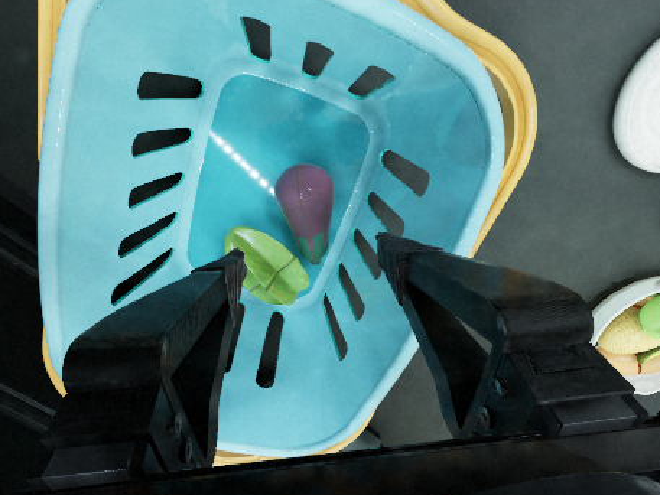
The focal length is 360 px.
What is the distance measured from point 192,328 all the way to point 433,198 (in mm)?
142

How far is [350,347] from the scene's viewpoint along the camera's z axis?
241 millimetres

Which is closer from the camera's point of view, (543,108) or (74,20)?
(74,20)

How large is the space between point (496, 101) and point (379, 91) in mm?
83

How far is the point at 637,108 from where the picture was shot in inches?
10.75

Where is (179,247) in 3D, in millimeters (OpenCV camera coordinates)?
(-125, 1, 293)

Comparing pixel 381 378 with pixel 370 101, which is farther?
pixel 370 101

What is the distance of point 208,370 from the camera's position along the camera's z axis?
108 mm

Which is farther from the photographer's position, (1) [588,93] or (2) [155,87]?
(1) [588,93]

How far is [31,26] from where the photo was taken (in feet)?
0.755

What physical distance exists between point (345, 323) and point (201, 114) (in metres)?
0.178

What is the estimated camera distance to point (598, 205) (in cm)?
30.7

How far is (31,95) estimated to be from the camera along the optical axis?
24.5 cm

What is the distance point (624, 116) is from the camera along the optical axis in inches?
10.53

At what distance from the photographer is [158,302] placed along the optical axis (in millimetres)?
93

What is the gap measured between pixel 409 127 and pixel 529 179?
13.3 centimetres

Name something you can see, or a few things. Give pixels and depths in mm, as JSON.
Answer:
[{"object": "toy star fruit", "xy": [280, 283], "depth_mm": 273}, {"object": "toy eggplant", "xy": [301, 201], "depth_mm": 240}]

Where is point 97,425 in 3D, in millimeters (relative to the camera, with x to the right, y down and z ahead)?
(-43, 33, 63)
